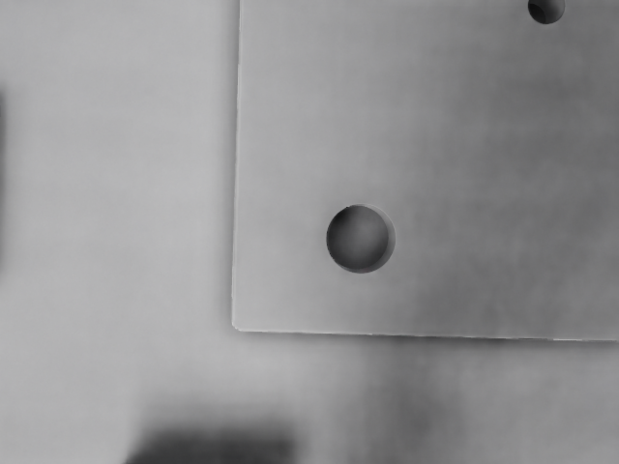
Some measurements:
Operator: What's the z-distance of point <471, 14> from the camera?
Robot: About 18.1 centimeters from the camera.
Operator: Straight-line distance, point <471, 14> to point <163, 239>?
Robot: It comes to 9.6 centimeters.
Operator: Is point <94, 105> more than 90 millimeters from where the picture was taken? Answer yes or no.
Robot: yes
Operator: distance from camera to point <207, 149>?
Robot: I'd say 19.4 centimeters.
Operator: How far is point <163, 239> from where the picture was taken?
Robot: Somewhere near 19.4 centimeters.
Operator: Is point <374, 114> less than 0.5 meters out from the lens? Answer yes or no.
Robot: yes
